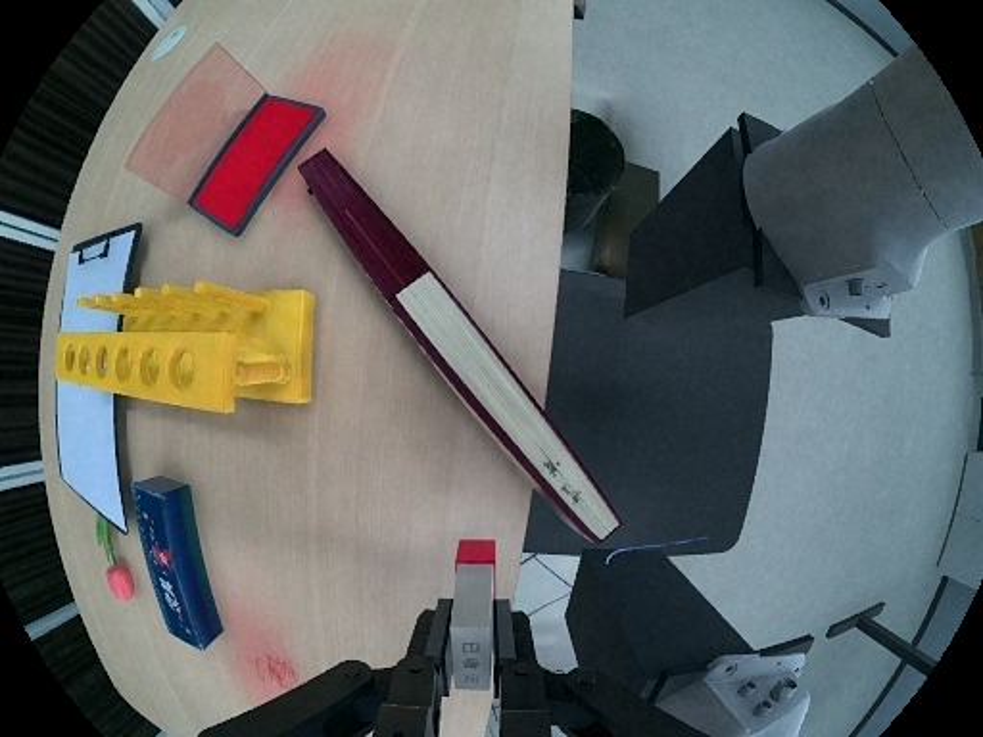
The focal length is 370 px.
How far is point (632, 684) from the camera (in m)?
0.245
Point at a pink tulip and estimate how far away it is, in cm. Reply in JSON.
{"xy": [106, 530], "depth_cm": 21.6}
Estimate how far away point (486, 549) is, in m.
0.151
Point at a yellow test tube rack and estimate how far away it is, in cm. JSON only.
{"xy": [198, 350], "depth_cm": 14.0}
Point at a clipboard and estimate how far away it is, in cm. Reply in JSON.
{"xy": [98, 430], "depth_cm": 21.4}
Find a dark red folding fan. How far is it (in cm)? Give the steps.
Location: (423, 300)
Endpoints: (434, 366), (481, 330)
Size in the image = √((481 − 434)² + (366 − 330)²) = 59 px
Actual size ≈ 3.3 cm
Distance from the camera = focal length × actual size ÷ size in the image = 370 × 3.3 ÷ 59 = 20.7 cm
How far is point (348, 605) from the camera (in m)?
0.226
